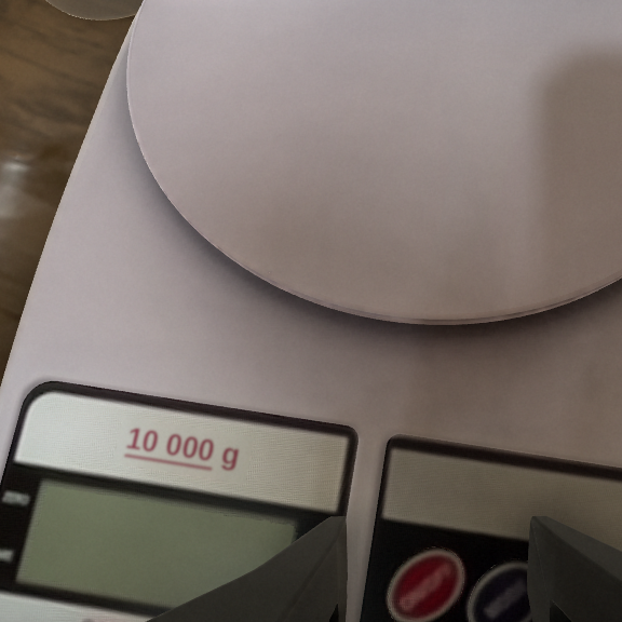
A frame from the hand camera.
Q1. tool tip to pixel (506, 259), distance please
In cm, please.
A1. approx. 5.6 cm

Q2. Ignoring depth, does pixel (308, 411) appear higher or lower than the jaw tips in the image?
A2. higher

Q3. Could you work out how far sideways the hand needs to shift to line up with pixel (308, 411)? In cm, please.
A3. 2.5 cm to the left

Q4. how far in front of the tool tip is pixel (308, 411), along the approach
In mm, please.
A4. approx. 25 mm

